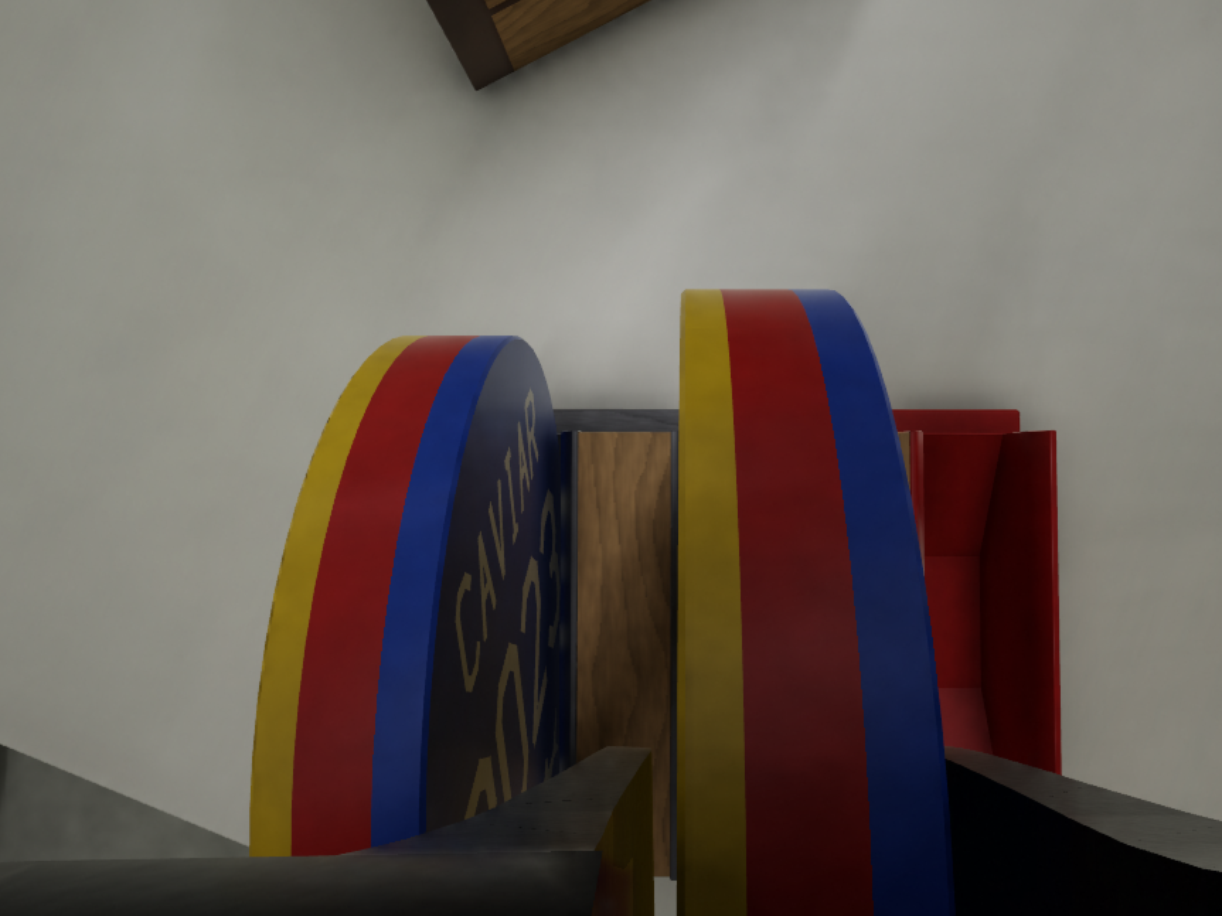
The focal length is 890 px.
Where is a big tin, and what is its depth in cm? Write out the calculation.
Pixel: (800, 844)
Edges: (678, 631), (931, 631)
Size in pixels = 931 - 678 = 253 px
Actual size ≈ 2.0 cm
Distance = focal length × actual size / size in pixels = 890 × 2.0 / 253 = 7.0 cm
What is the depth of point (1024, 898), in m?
0.060
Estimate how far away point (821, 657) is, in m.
0.068
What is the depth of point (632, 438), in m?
0.193
